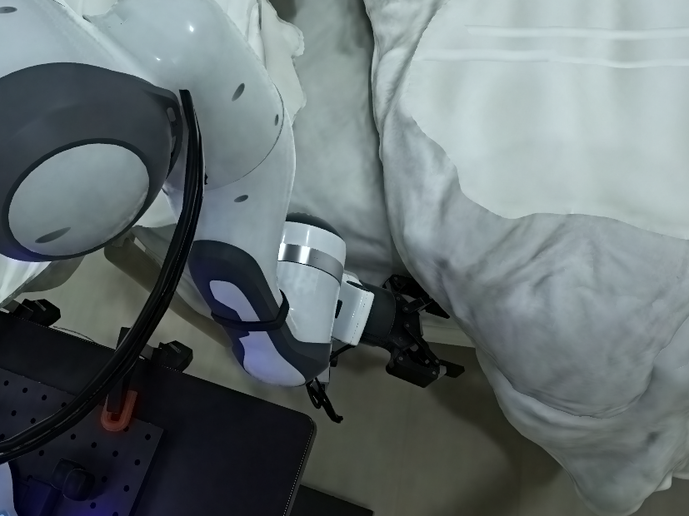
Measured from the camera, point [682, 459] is 881 millimeters away.
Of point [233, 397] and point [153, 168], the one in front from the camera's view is point [153, 168].
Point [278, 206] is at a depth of 478 millimeters.
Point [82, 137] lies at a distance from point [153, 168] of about 45 millimeters.
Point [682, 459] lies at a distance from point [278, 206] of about 714 millimeters.
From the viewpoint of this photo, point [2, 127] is 254 millimeters away.
